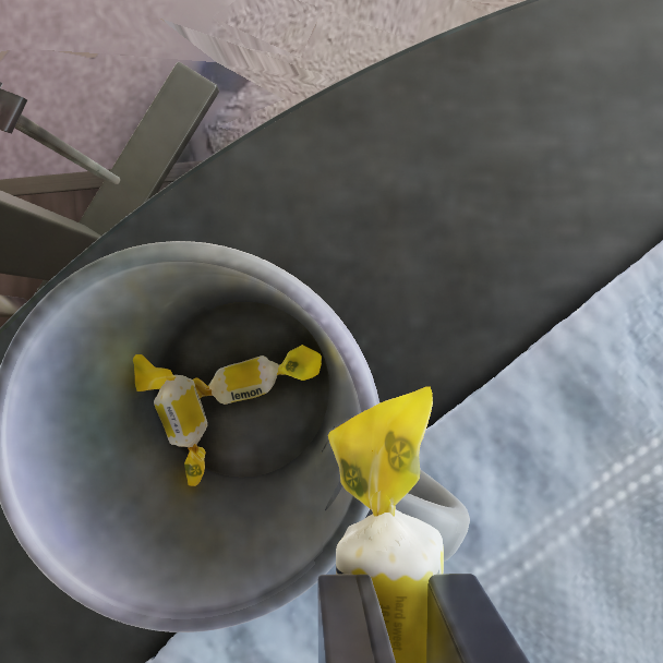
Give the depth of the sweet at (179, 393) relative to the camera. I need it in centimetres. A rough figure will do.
Around 21 centimetres.

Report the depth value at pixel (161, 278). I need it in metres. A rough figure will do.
Around 0.17 metres.

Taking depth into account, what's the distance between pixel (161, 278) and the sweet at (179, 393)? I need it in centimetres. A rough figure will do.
Around 6 centimetres.

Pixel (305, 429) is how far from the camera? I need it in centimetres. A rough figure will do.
Around 24 centimetres.

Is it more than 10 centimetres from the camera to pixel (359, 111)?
Yes.

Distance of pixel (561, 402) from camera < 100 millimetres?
No.

